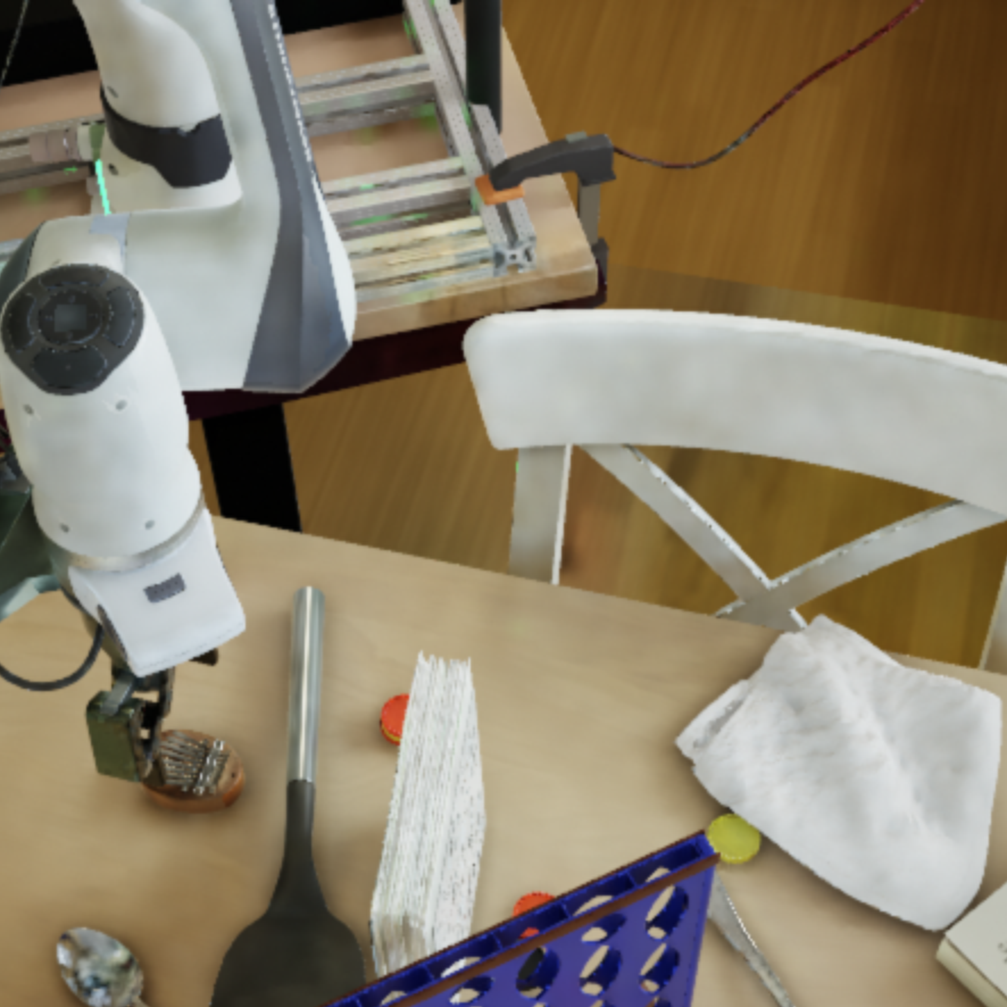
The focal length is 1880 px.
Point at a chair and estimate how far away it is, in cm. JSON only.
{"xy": [619, 389], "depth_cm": 122.6}
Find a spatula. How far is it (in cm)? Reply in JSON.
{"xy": [273, 971], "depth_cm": 109.1}
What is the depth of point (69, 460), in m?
0.901
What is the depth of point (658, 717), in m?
1.210
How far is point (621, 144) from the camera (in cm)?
268.2
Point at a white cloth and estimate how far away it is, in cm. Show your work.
Pixel: (867, 776)
Endpoints: (717, 700), (988, 826)
Span in pixels = √((988 - 717)² + (826 - 700)²) = 299 px
Physical span ≈ 17.8 cm
Depth = focal length × physical span / span in pixels = 1880 × 17.8 / 299 = 111.9 cm
